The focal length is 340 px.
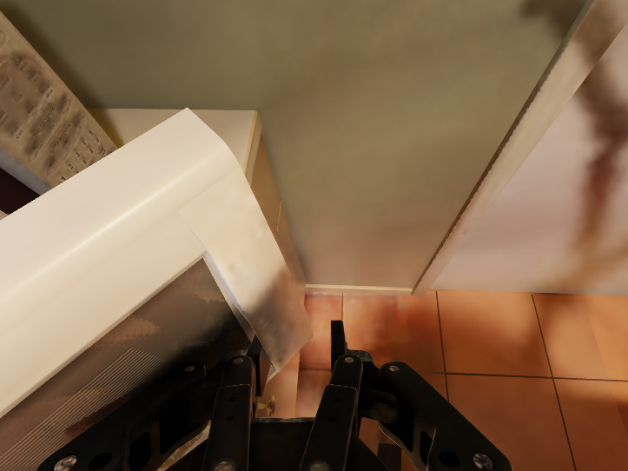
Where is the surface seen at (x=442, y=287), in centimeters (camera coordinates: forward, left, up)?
(128.8, -49.1, -18.8)

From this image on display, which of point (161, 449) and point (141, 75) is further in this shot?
point (141, 75)

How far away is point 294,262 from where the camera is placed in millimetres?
966

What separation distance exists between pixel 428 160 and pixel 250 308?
53.3cm

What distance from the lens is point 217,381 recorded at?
149 mm

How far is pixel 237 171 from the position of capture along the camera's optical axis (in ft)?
0.32

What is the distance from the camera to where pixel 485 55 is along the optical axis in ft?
1.29

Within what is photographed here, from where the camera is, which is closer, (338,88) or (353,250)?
(338,88)

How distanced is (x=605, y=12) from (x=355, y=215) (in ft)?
1.79

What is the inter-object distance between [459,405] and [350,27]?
1186mm

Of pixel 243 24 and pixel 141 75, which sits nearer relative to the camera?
pixel 243 24

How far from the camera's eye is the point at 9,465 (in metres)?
0.12

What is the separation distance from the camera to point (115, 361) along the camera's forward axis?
0.12 m

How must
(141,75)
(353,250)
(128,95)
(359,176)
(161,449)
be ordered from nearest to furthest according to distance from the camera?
1. (161,449)
2. (141,75)
3. (128,95)
4. (359,176)
5. (353,250)

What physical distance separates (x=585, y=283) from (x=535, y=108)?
3.309 ft

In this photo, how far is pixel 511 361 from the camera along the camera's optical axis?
118.5 cm

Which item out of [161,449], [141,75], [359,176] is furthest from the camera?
[359,176]

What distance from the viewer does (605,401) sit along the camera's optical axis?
3.640ft

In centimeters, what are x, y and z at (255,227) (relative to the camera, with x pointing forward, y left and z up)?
(11.9, 1.9, 0.4)

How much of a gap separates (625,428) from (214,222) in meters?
1.53

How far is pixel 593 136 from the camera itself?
52.3 centimetres

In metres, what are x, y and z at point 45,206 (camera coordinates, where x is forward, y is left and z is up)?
(0.087, 0.065, 0.008)

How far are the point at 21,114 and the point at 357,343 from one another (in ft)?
3.75
